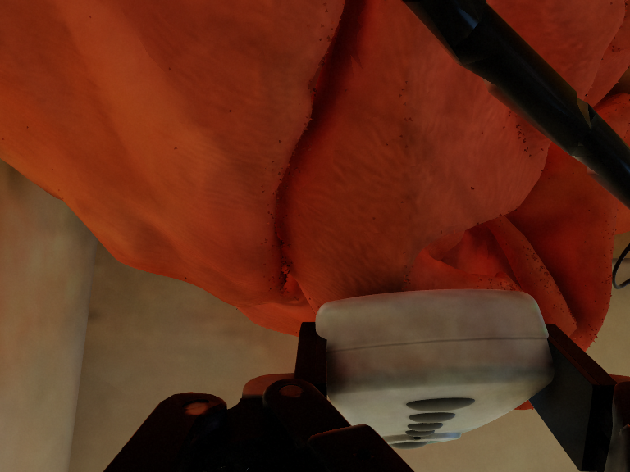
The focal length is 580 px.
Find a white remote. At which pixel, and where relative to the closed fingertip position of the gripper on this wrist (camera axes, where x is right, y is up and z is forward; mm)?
[490,338], offset (12, 7, -26)

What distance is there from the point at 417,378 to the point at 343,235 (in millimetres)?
44

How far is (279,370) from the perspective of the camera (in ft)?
1.59

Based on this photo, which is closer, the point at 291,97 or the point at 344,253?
the point at 291,97

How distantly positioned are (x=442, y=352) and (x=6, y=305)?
0.30 metres

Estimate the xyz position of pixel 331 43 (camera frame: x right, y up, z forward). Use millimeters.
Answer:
(4, 48, 145)

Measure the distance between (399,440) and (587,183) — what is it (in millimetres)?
153

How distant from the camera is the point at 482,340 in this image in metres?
0.14

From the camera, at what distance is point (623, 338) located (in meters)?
0.51

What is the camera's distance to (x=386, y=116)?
5.49 inches

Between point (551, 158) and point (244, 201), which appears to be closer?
point (244, 201)

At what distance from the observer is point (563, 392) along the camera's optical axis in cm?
14.1

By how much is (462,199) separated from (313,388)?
67mm

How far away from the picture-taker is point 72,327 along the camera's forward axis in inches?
18.06

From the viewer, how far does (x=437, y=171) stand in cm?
14.6

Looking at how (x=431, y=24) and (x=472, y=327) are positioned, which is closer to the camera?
(x=431, y=24)

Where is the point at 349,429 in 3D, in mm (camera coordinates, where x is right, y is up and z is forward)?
(6, -32, 97)

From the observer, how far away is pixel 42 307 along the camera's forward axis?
399 mm
